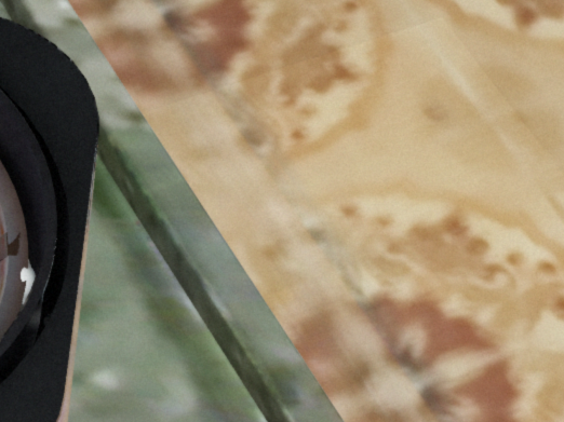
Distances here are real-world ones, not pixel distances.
How far is it from point 226,15 over to point 538,89?
roughly 26.2 cm
How far is it from point 3,35 over to point 66,212?
roughly 5.3 cm
How far is it from point 37,287 over to point 79,246?
roughly 1.9 cm
In terms of depth, which comes first from the camera: point 79,246 or point 226,15?
point 79,246
Does point 66,212 appear closer to the camera than point 538,89 in this picture?
yes
Would you say point 3,35 or point 195,58 is farther from the camera?
point 195,58
Could you estimate how far point 37,287 is from the camera?
roughly 62.0 cm
